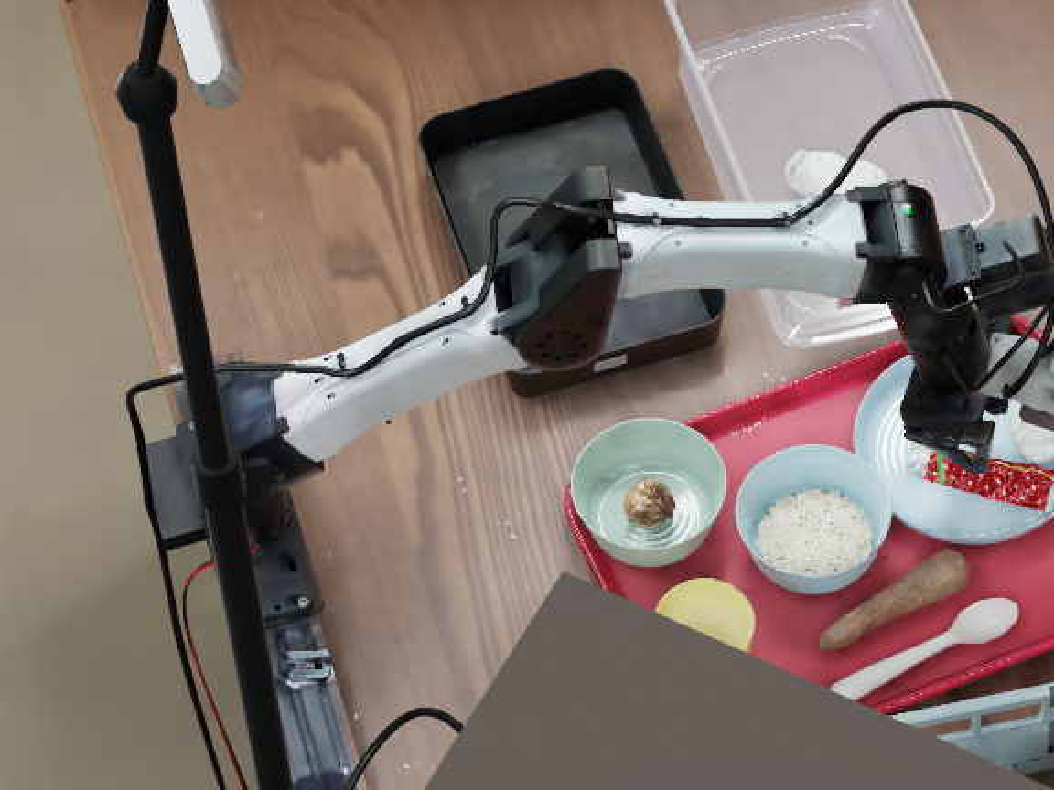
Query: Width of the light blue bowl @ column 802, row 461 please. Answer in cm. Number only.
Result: 12
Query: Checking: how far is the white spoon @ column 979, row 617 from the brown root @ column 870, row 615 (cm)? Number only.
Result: 9
